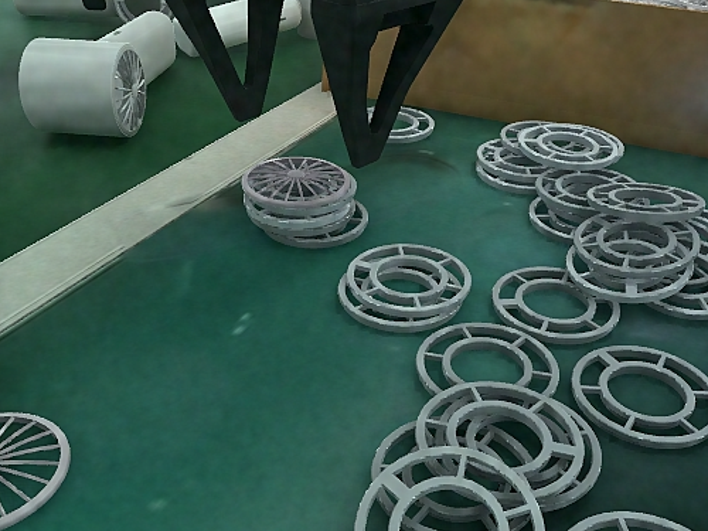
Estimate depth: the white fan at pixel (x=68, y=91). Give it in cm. Its depth is about 44.8cm.
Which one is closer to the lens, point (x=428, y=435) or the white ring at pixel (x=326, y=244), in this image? Going with point (x=428, y=435).
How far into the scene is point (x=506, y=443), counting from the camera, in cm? It's about 25.6cm away.
